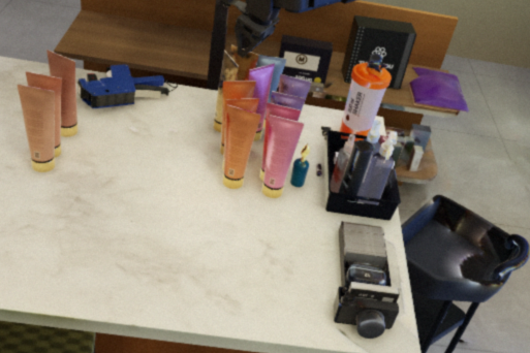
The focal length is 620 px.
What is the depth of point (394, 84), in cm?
279.0
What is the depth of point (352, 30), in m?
2.70
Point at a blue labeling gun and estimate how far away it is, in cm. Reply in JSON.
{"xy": [110, 90], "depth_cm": 150.8}
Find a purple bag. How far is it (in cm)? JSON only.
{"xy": [441, 94], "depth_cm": 276.2}
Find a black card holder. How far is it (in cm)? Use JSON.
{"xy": [354, 311], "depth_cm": 111.4}
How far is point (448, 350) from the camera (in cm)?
200.4
